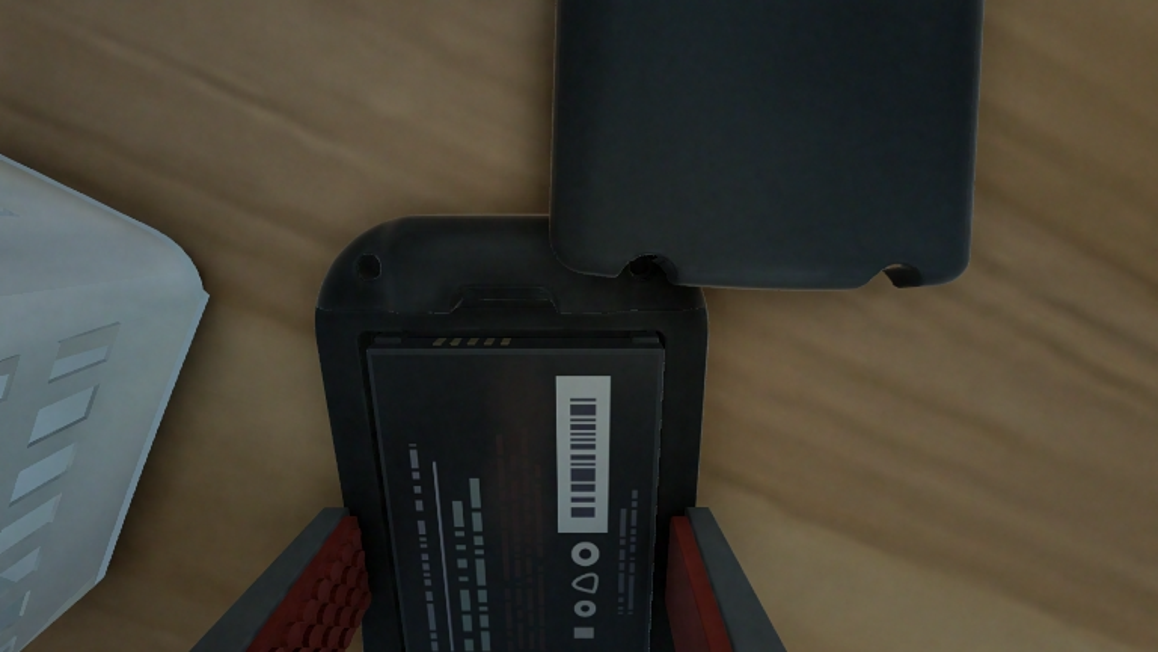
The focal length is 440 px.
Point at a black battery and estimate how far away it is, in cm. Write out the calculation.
Pixel: (480, 521)
Edges: (384, 492), (657, 492)
Apparent size = 657 - 384 = 273 px
Physical size ≈ 5.2 cm
Distance from the camera = focal length · physical size / apparent size = 440 · 5.2 / 273 = 8.4 cm
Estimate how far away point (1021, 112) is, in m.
0.084
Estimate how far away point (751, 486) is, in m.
0.106
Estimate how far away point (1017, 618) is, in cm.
11.6
